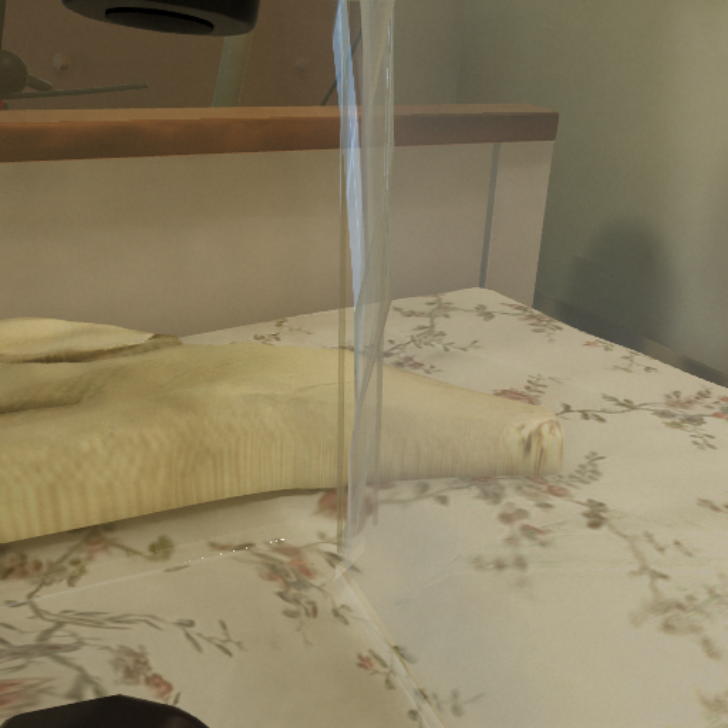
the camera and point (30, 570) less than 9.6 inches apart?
Nope.
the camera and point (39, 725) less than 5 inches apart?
Yep.
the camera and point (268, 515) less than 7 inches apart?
Nope.
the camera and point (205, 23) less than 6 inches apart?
Yep.
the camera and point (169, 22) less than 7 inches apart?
Yep.
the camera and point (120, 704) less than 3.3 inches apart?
Yep.
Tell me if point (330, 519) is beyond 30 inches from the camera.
Nope.
